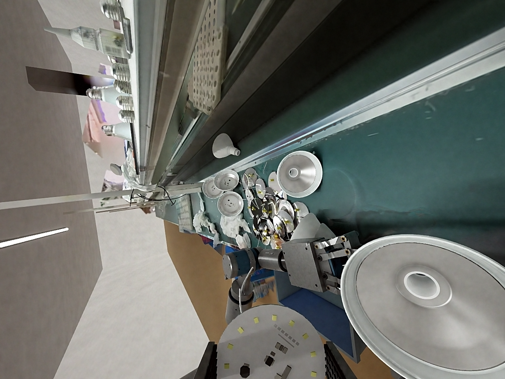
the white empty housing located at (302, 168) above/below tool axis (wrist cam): up by 22 cm
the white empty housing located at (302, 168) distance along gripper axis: 36 cm
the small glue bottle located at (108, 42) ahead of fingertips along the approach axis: 4 cm
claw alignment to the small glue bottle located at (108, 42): left by 17 cm and up by 29 cm
